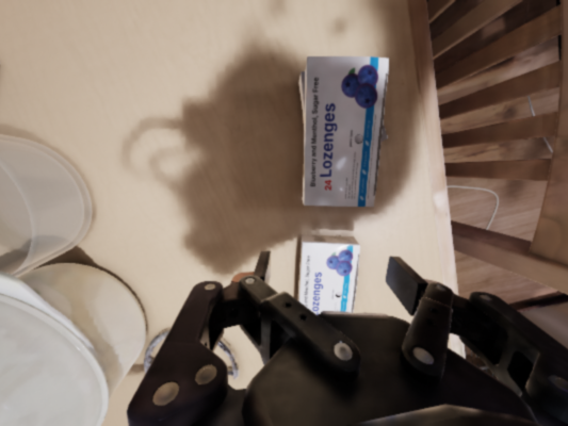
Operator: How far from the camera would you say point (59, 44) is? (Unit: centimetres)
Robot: Approximately 22.9 cm
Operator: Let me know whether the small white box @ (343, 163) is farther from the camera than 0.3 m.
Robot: No
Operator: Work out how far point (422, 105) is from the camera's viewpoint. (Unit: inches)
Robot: Approximately 8.7 in
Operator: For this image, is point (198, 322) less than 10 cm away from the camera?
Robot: Yes
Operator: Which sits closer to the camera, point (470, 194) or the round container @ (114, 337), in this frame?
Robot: The round container @ (114, 337)
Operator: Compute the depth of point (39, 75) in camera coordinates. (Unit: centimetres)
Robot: Approximately 23.7 cm
